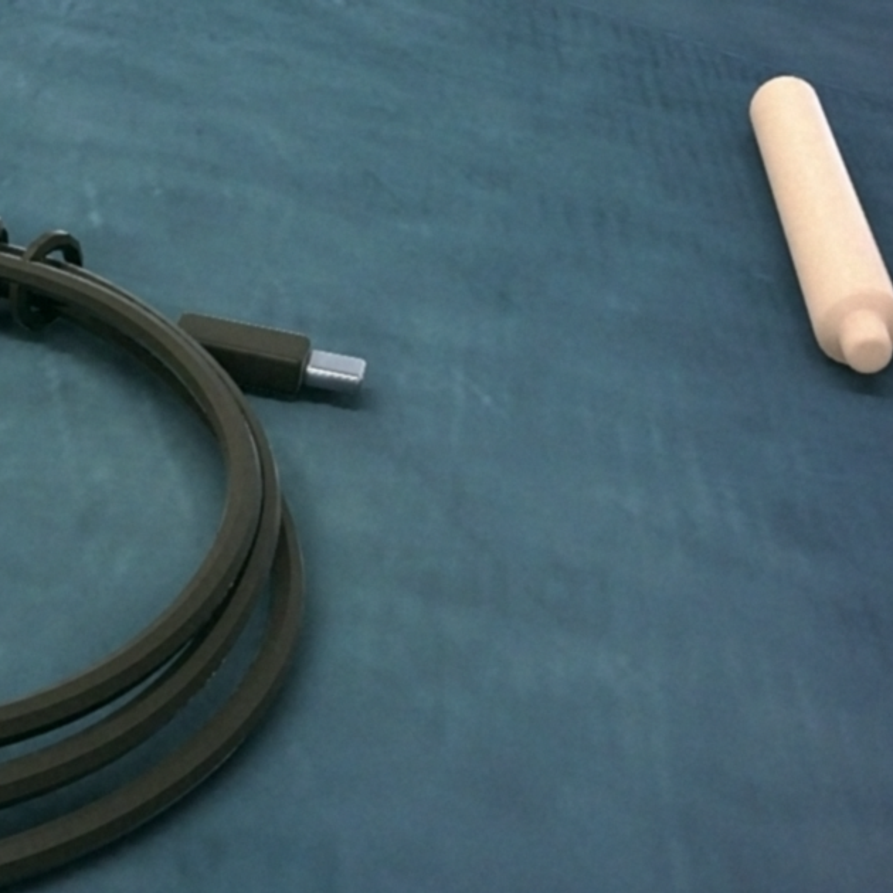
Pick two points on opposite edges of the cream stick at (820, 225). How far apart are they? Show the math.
Physical span ≈ 1.1 cm
Endpoints: (787, 237), (862, 212)
Apparent span = √((862 - 787)² + (237 - 212)²) = 79 px
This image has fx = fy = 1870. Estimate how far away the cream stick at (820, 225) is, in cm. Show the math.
Distance = focal length · physical span / apparent span = 1870 · 1.1 / 79 = 26.0 cm
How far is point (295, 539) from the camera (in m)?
0.187
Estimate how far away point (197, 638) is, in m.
0.164
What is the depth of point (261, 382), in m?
0.218
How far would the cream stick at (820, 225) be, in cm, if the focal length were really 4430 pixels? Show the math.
Distance = focal length · physical span / apparent span = 4430 · 1.1 / 79 = 61.7 cm
